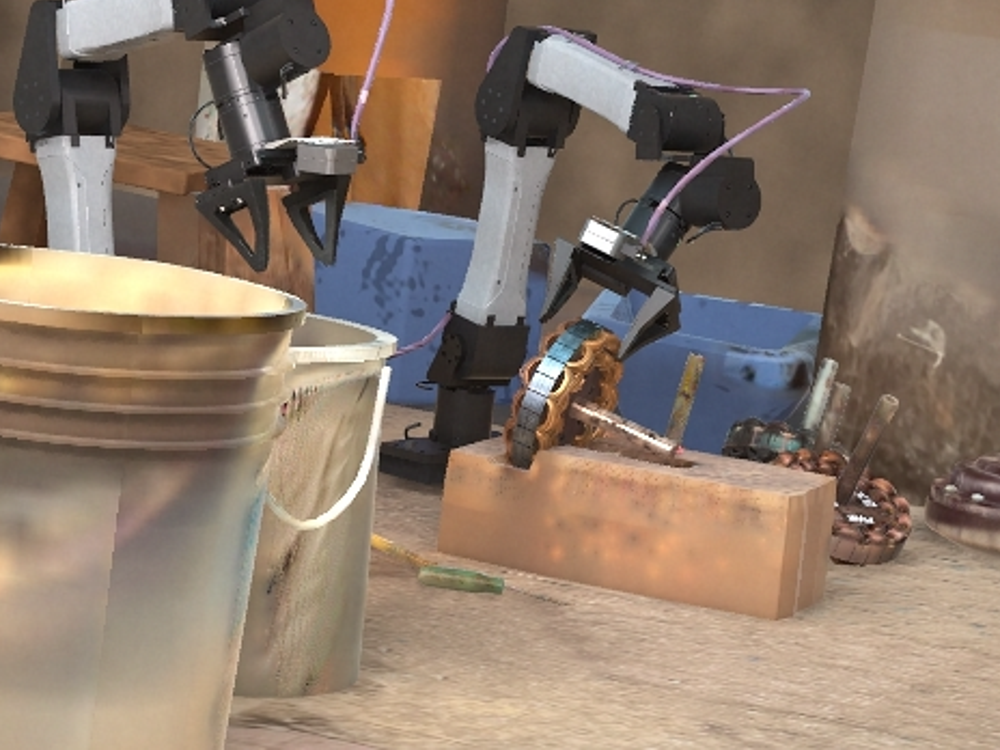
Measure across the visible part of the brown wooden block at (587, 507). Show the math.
Real size: about 37.9 cm
Opposite edges: (444, 480), (829, 553)
Apparent size = sqrt((829 - 444)^2 + (553 - 480)^2) = 392 px
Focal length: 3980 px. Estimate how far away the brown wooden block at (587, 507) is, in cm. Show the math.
Distance from the camera = focal length * real size / apparent size = 3980 * 37.9 / 392 = 384.8 cm
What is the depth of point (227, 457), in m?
2.822
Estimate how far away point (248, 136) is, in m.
3.493
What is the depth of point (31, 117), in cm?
369.7
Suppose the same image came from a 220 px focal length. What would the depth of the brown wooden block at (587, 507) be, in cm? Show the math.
Distance from the camera = focal length * real size / apparent size = 220 * 37.9 / 392 = 21.3 cm
